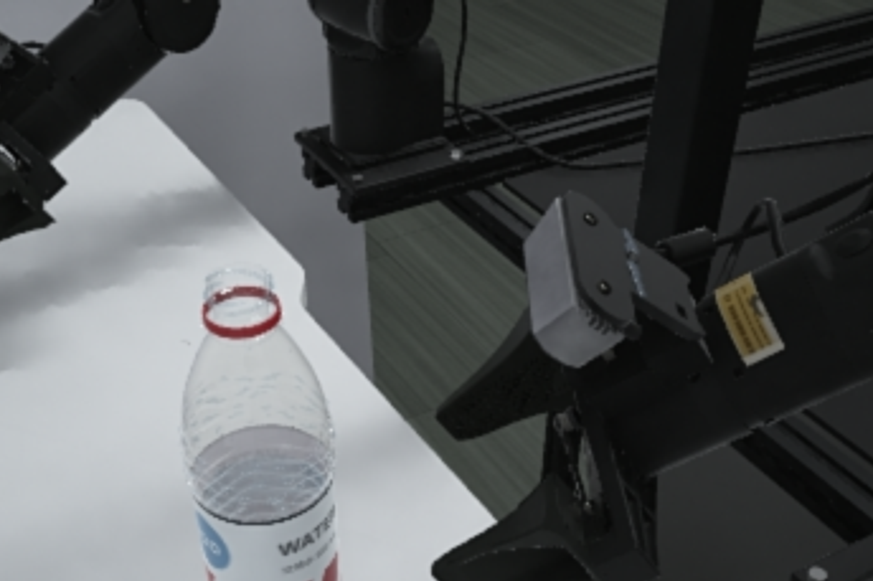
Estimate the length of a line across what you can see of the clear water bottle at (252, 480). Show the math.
Real size ≈ 6.1 cm
Opposite edges: (190, 487), (334, 473)
Apparent size = √((334 - 190)² + (487 - 473)²) = 145 px
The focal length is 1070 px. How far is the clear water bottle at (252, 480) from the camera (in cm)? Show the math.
Distance = focal length × real size / apparent size = 1070 × 6.1 / 145 = 45.0 cm
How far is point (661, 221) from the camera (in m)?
0.69
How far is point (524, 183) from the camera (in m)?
0.95
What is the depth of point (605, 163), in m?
0.96
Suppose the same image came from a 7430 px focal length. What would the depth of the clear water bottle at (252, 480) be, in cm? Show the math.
Distance = focal length × real size / apparent size = 7430 × 6.1 / 145 = 312.6 cm
